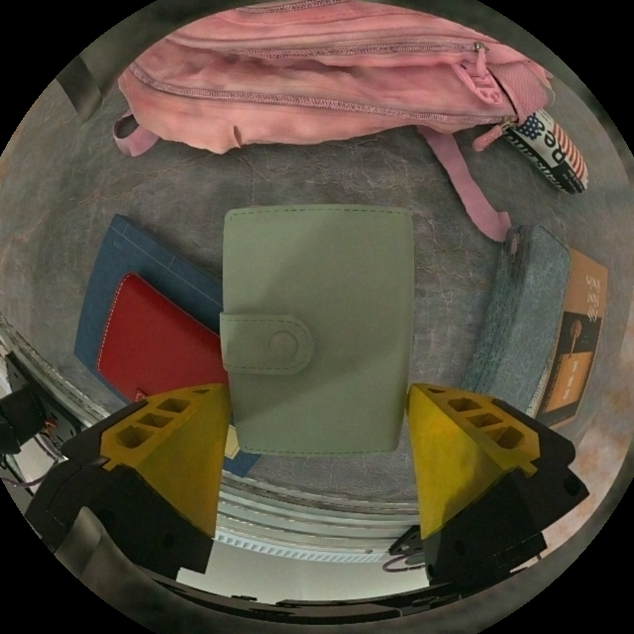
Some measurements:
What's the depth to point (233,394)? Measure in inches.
It's about 3.6 in away.

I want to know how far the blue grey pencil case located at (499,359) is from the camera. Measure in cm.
I'd say 13.3 cm.

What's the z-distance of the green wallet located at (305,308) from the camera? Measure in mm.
About 87 mm.

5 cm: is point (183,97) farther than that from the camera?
Yep.

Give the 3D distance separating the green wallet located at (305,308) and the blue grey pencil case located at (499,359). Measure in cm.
Somewhere around 14.1 cm.

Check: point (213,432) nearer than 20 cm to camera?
Yep.

